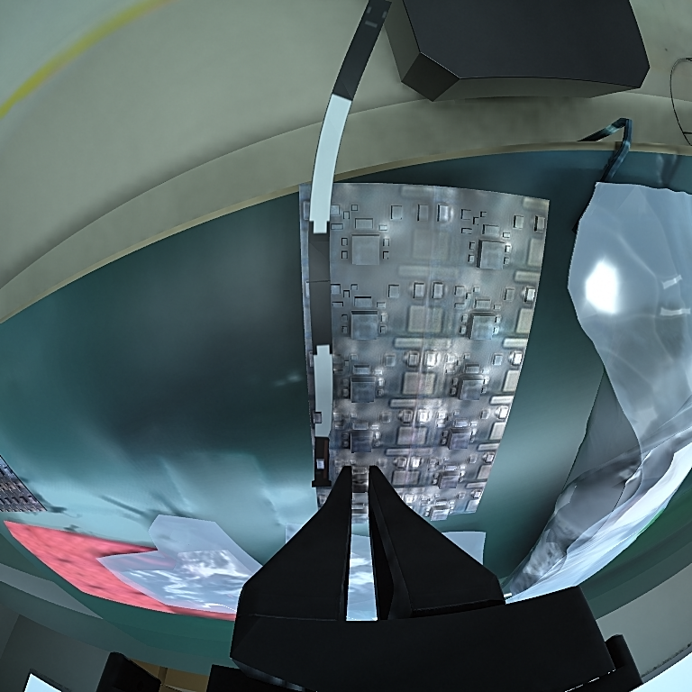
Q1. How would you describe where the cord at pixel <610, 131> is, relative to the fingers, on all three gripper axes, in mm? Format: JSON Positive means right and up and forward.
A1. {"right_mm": 128, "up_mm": 152, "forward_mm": 50}

